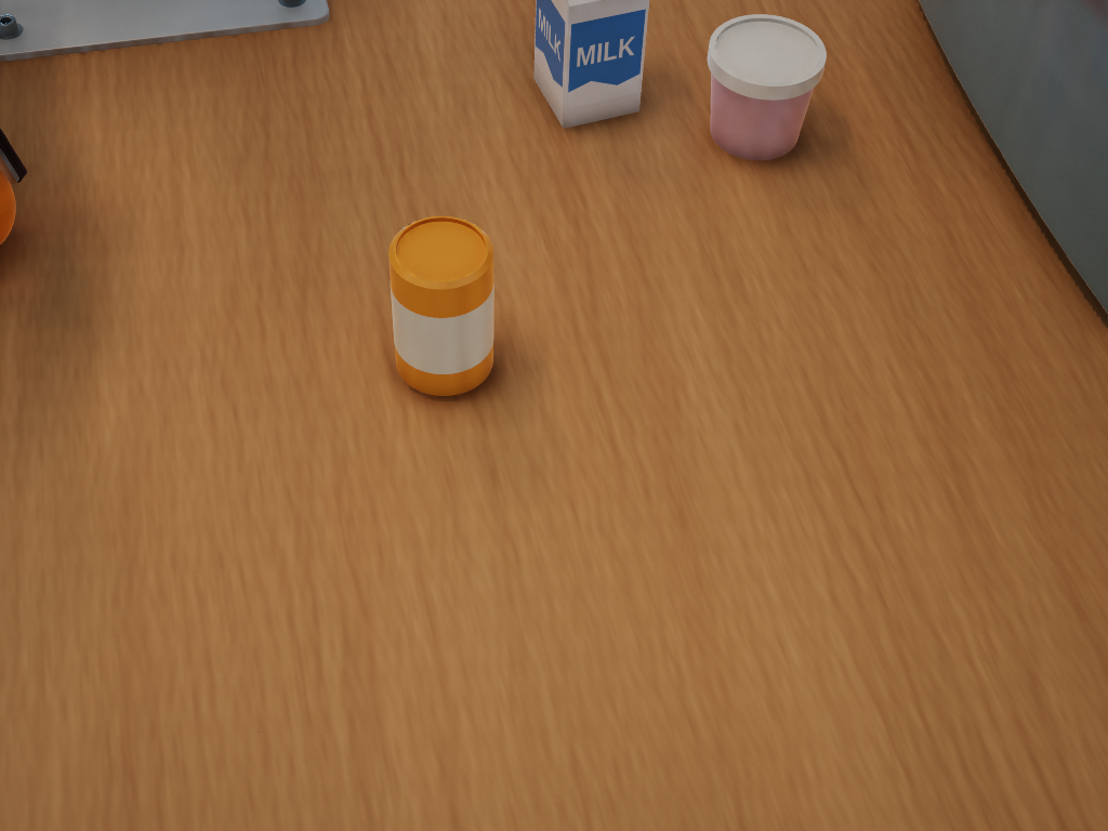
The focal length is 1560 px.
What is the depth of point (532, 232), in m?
0.73
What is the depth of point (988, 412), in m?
0.67
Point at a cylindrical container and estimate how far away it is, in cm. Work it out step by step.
Location: (437, 308)
Edge pixels: (439, 216), (445, 395)
Span in pixels = √((445 - 439)² + (395 - 216)²) = 179 px
Physical span ≈ 7.6 cm
Distance = focal length · physical span / span in pixels = 1560 · 7.6 / 179 = 66.2 cm
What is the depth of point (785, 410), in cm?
66.7
